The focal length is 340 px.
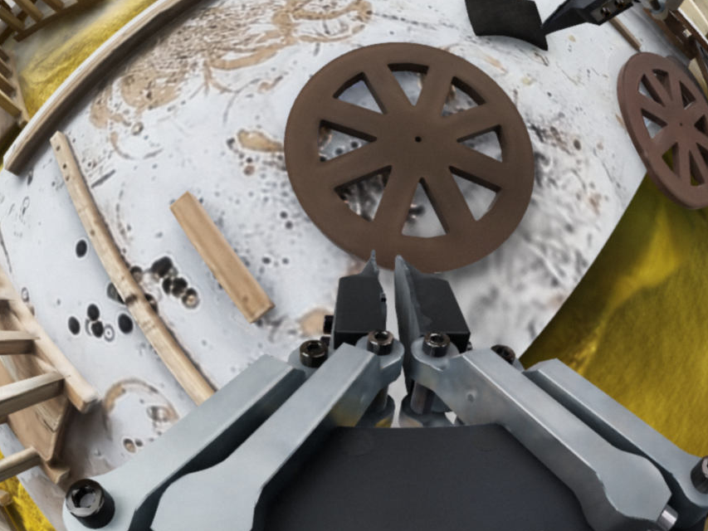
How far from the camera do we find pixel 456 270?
156mm

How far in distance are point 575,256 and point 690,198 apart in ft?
0.434

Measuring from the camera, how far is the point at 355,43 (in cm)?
16.9

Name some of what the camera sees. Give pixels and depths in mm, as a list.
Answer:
- thin stick (104, 253): 145 mm
- short wooden block (250, 297): 142 mm
- brown spoked wheel (407, 139): 154 mm

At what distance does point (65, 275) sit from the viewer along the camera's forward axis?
0.493 feet

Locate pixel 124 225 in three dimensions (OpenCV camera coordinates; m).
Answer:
(-0.126, -0.021, 0.154)

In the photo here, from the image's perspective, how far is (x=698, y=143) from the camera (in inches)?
6.12

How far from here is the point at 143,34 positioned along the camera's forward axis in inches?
6.35

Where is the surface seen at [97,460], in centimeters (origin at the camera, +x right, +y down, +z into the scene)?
(-15.7, 12.1, 14.0)

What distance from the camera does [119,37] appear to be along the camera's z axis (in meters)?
0.151

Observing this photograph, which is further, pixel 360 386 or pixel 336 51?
pixel 336 51

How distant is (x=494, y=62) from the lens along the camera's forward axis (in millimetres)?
170

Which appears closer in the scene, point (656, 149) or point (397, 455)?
point (397, 455)

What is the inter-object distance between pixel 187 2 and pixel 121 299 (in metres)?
0.202

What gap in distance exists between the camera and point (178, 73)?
0.540 ft

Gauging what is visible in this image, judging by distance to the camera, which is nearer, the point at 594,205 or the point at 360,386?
the point at 360,386

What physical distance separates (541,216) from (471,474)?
0.158 meters
